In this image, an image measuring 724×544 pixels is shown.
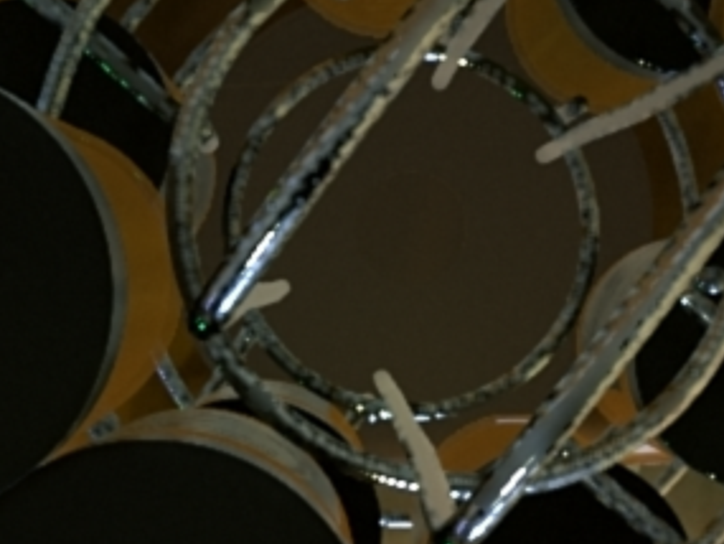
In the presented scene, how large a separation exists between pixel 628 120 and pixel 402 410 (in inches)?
2.20

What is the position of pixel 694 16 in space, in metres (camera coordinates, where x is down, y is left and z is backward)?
(-0.031, -0.041, -0.236)

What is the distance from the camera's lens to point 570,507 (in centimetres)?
30.7

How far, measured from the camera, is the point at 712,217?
0.150m

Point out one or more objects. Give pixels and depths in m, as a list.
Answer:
- wire spice rack (374, 209): 0.406 m

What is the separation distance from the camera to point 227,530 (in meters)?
0.178

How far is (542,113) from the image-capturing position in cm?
36.7

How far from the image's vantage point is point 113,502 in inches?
7.02

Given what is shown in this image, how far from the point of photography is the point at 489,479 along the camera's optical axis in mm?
156

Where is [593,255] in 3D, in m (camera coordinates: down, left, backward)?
(-0.003, -0.044, -0.368)

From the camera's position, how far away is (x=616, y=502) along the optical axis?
10.68 inches

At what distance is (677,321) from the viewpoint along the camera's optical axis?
12.11 inches
